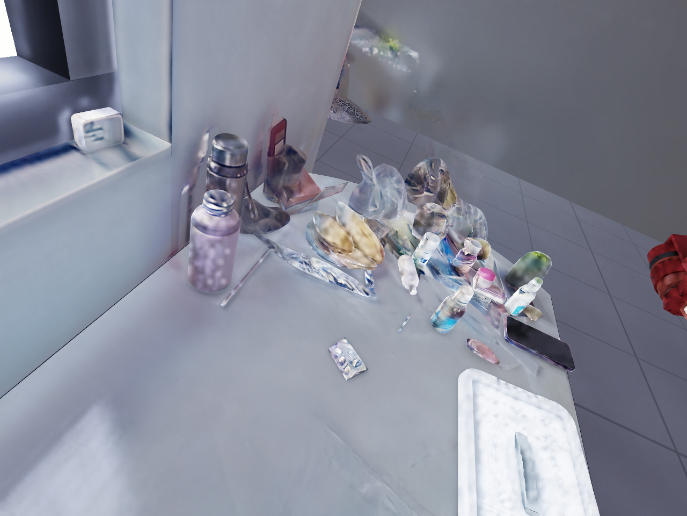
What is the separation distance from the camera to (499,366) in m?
0.742

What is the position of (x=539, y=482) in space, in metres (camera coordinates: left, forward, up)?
(-0.313, 0.580, -0.358)

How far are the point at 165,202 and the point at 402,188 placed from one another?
586mm

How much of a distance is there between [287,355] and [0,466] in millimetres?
358

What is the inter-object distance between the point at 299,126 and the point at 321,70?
0.161 m

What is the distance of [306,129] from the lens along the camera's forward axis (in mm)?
1127

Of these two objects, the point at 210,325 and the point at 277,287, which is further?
the point at 277,287

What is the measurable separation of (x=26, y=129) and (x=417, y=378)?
66.0 centimetres

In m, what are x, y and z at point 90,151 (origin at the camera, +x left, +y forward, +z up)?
(0.322, 0.464, 0.135)

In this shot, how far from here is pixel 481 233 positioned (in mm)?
1091

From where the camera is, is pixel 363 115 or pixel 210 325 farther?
pixel 363 115

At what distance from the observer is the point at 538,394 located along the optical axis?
721 millimetres

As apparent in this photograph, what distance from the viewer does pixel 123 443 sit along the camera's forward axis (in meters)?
0.448

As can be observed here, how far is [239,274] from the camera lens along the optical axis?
70.5 cm

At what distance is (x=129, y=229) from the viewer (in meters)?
0.533

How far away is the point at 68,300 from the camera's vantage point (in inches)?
18.86

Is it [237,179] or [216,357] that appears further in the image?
[237,179]
